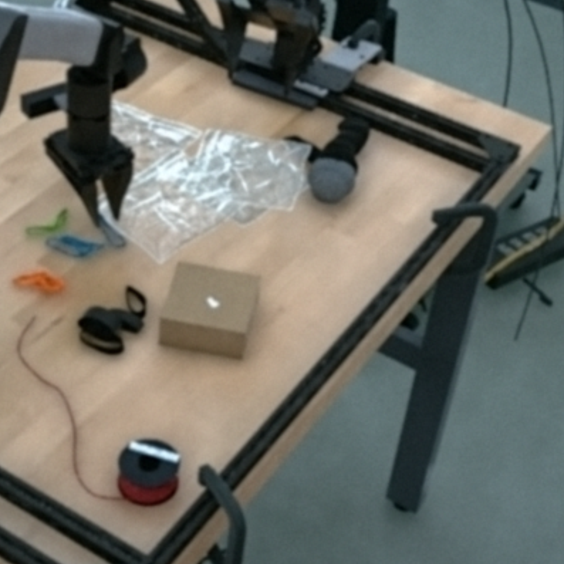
### Tell me the distance from the viewpoint to the clear plastic bag @ column 151, row 210. (in metres) Tell me briefly.
Estimated at 1.65 m.

### Seen from the camera, which is farther off, the brown cardboard box @ column 206, row 324 or the spot at pixel column 505, row 294? Tell me briefly.
The farther one is the spot at pixel column 505, row 294.

### how far is it the clear plastic bag @ column 151, row 210 to the brown cardboard box @ column 206, row 324
(in metres) Tell me briefly.
Best guess: 0.25 m.

### Identify whichever of the spot at pixel column 462, row 255 and the spot at pixel column 357, row 489 lies farther from the camera. Tell me briefly.
The spot at pixel column 357, row 489 is further away.

### how far between the spot at pixel column 505, row 294 and the spot at pixel column 256, row 54
(in metres) Tell me briefly.
Somewhere around 1.26 m.

